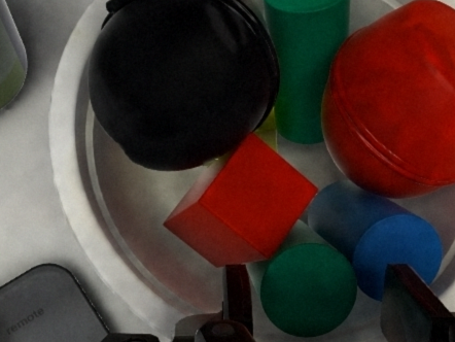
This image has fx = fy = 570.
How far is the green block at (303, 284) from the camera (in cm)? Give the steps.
Real span ≈ 3.1 cm
Edges: (276, 250), (338, 326)
Span in pixels = √((338 − 276)² + (326 − 250)²) = 98 px
Distance = focal length × real span / span in pixels = 570 × 3.1 / 98 = 18.0 cm
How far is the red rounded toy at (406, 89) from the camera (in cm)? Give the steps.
Real span ≈ 5.7 cm
Edges: (372, 22), (453, 183)
Span in pixels = √((453 − 372)² + (183 − 22)²) = 180 px
Distance = focal length × real span / span in pixels = 570 × 5.7 / 180 = 18.1 cm
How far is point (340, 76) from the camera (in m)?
0.182
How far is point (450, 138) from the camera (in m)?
0.172
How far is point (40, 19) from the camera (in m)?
0.246
